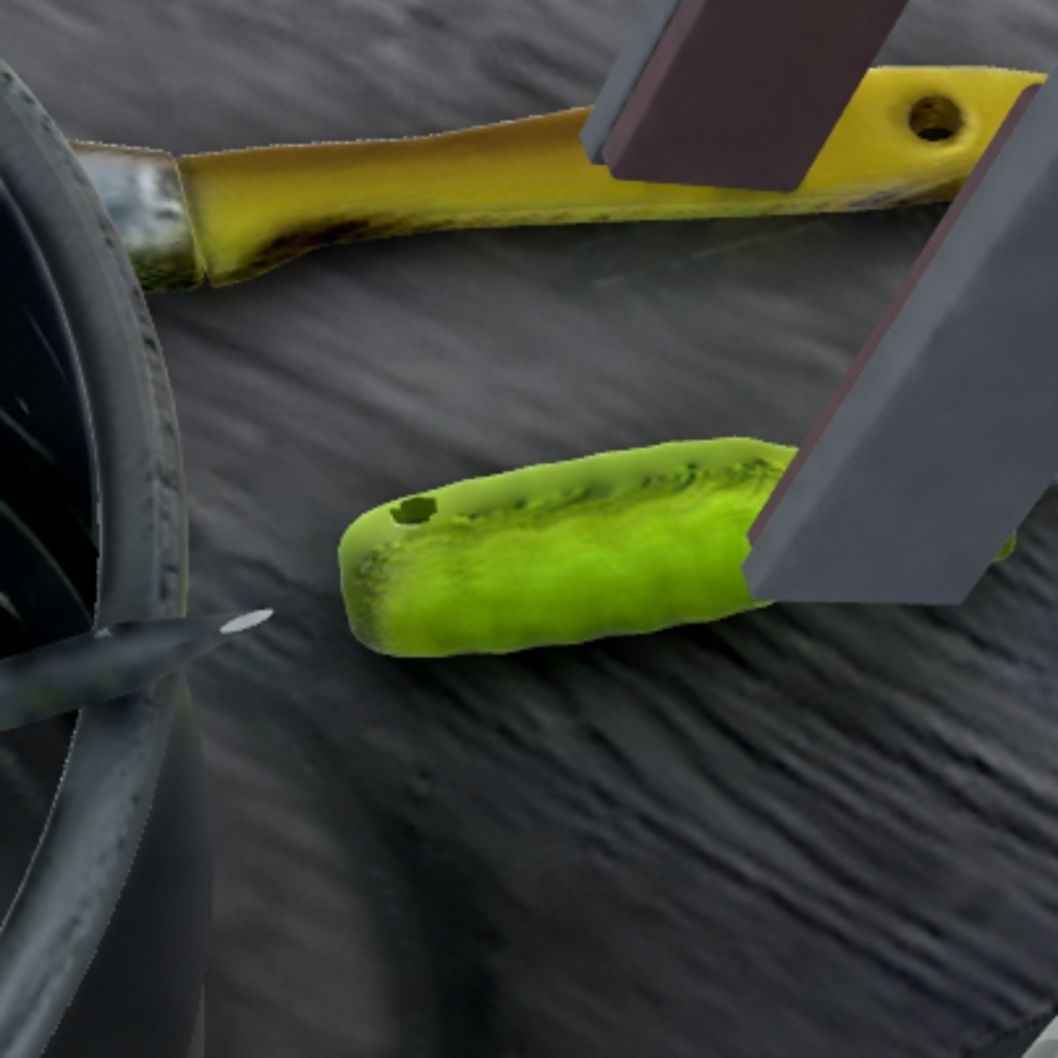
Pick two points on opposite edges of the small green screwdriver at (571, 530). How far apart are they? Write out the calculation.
Real size ≈ 2.1 cm
Edges: (560, 461), (589, 641)
Size in the image = √((589 - 560)² + (641 - 461)²) = 182 px
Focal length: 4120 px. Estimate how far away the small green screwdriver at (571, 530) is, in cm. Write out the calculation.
Distance from the camera = focal length · real size / size in the image = 4120 · 2.1 / 182 = 47.5 cm
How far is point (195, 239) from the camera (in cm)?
50.1
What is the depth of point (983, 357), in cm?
32.0
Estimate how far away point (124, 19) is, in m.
0.525
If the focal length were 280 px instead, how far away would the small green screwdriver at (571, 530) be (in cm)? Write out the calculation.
Distance from the camera = focal length · real size / size in the image = 280 · 2.1 / 182 = 3.2 cm
